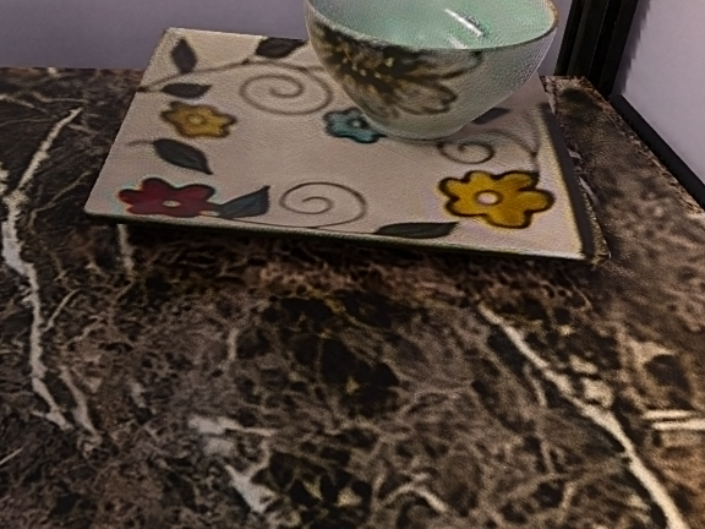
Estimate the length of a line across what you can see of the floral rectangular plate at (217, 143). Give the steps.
Actual size ≈ 21.0 cm
Edge pixels: (122, 123), (573, 164)
Size in pixels = √((573 − 122)² + (164 − 123)²) = 453 px
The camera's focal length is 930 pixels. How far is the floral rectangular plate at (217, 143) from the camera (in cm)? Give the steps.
Depth = focal length × actual size / size in pixels = 930 × 21.0 / 453 = 43.1 cm
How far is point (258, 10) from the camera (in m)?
0.58
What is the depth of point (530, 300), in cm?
37.2
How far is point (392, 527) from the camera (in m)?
0.28
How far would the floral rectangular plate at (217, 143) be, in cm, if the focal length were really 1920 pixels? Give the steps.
Depth = focal length × actual size / size in pixels = 1920 × 21.0 / 453 = 89.0 cm
